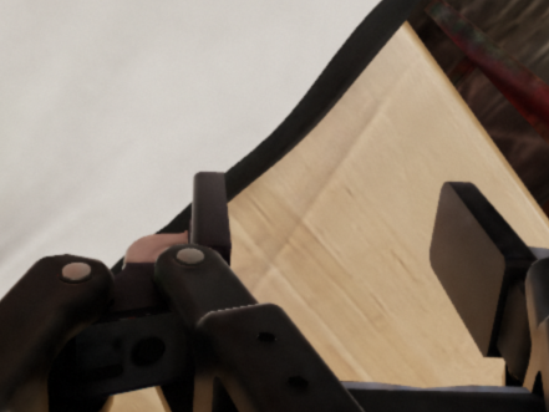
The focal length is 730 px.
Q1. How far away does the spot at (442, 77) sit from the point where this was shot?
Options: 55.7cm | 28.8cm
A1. 28.8cm

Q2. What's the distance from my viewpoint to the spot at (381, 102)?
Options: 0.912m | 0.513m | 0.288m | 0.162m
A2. 0.288m

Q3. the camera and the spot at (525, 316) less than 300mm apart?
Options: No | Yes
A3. Yes

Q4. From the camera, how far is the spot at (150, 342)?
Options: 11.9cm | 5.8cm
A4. 11.9cm

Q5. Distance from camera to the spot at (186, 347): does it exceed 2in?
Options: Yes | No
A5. Yes

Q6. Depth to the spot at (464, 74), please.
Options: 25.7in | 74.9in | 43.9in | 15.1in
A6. 43.9in

